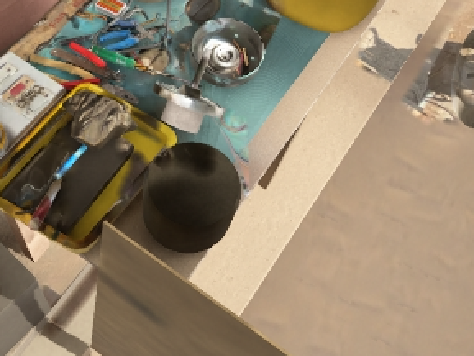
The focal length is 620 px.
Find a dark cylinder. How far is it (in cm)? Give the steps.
Pixel: (177, 217)
Edges: (191, 141), (191, 252)
Size in the image = 252 - 141 = 111 px
Actual size ≈ 16.9 cm
Distance from the camera = focal length · actual size / size in the image = 620 · 16.9 / 111 = 94.4 cm
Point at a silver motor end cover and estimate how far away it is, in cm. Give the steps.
Pixel: (222, 36)
Edges: (188, 52), (263, 52)
Size in the image = 263 - 188 = 75 px
Actual size ≈ 13.7 cm
Distance from the camera = focal length · actual size / size in the image = 620 · 13.7 / 75 = 113.3 cm
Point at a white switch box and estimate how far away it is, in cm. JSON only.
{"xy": [12, 77], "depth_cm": 104.2}
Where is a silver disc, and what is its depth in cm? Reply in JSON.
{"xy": [191, 100], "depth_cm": 97.3}
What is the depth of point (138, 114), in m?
1.022
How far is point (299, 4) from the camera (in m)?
1.171
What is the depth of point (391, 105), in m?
2.610
